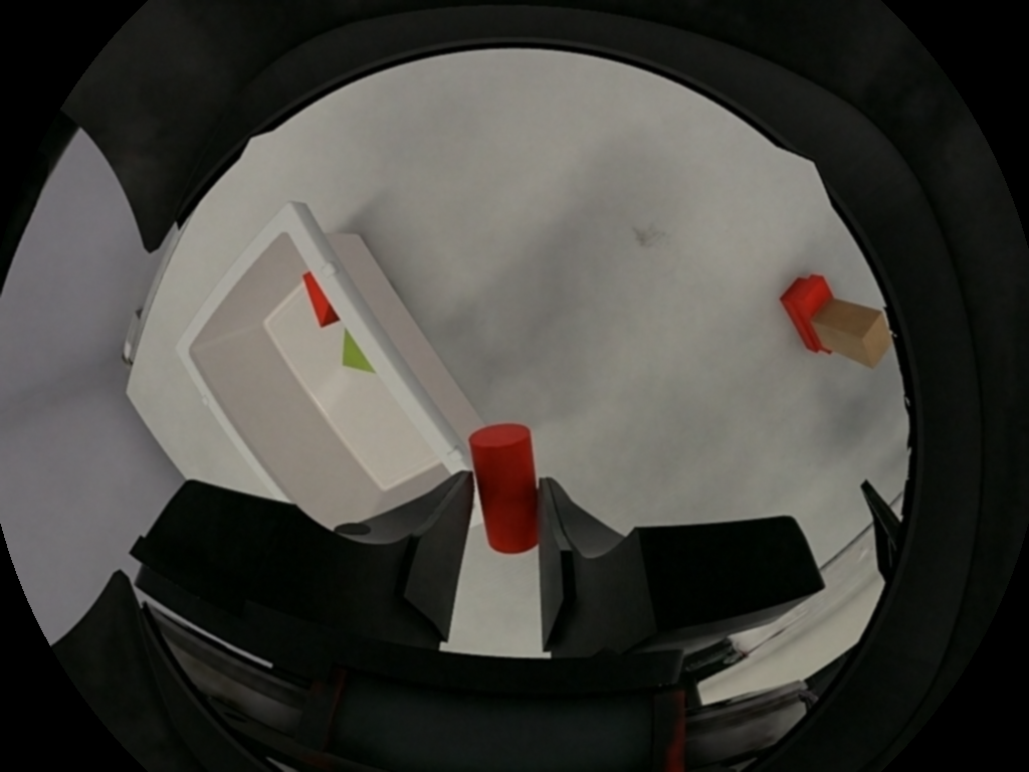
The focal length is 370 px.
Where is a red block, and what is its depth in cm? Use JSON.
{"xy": [502, 455], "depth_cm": 13.1}
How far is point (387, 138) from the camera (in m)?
0.183
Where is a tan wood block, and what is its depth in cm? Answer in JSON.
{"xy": [866, 346], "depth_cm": 13.7}
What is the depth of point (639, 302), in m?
0.213
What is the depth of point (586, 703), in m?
0.021
